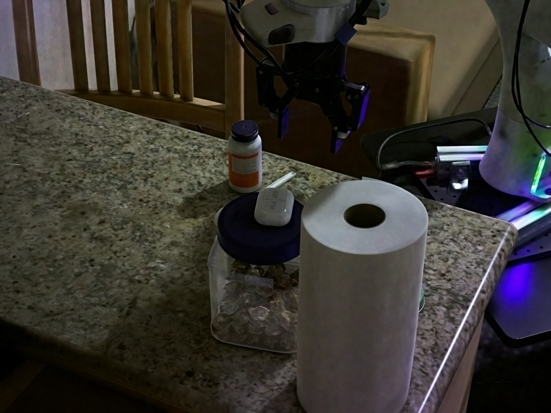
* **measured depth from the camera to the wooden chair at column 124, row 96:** 2.26m
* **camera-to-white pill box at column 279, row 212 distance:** 1.28m
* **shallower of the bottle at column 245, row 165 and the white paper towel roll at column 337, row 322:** The white paper towel roll
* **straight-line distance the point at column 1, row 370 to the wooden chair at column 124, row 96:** 0.93m
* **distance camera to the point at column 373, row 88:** 2.54m
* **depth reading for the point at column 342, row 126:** 1.31m
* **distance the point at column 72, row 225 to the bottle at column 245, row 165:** 0.27m
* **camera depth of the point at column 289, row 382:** 1.33m
